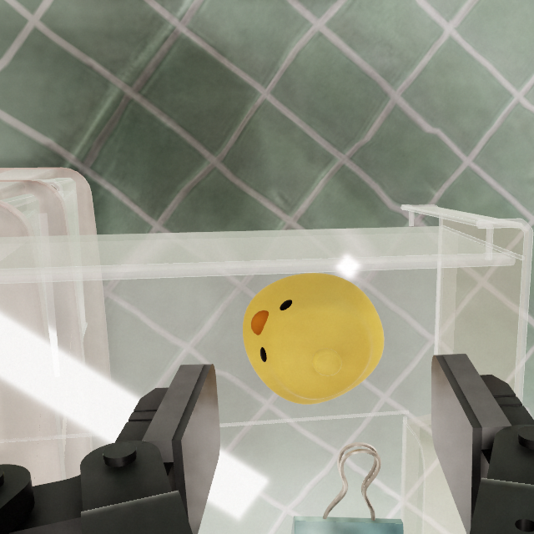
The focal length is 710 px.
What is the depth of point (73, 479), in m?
0.11
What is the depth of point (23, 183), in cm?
24.8
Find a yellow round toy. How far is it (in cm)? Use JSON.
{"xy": [286, 340], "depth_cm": 18.0}
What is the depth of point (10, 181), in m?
0.25
